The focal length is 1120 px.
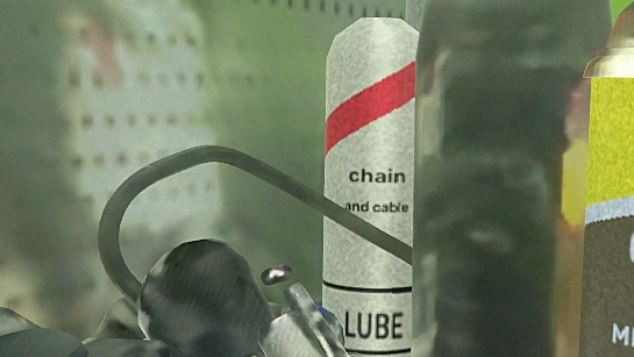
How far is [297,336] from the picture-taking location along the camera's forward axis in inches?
13.30

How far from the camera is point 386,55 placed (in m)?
0.48

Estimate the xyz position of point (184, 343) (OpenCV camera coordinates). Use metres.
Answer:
(-0.042, 0.052, 0.352)

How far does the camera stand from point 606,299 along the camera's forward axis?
35.2cm

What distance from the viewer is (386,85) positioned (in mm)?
480

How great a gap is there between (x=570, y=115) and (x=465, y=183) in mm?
45

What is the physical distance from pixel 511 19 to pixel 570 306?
108mm

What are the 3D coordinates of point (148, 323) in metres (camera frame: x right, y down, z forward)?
(-0.054, 0.047, 0.358)

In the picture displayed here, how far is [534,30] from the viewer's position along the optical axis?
402 millimetres

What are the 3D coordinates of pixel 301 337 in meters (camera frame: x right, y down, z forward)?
(-0.005, 0.049, 0.338)

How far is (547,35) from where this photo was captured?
40.2 centimetres

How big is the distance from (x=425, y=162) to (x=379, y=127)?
54mm

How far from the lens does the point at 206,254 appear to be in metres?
0.37

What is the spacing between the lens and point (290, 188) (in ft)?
1.51

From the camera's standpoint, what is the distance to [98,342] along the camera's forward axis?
33.2 cm
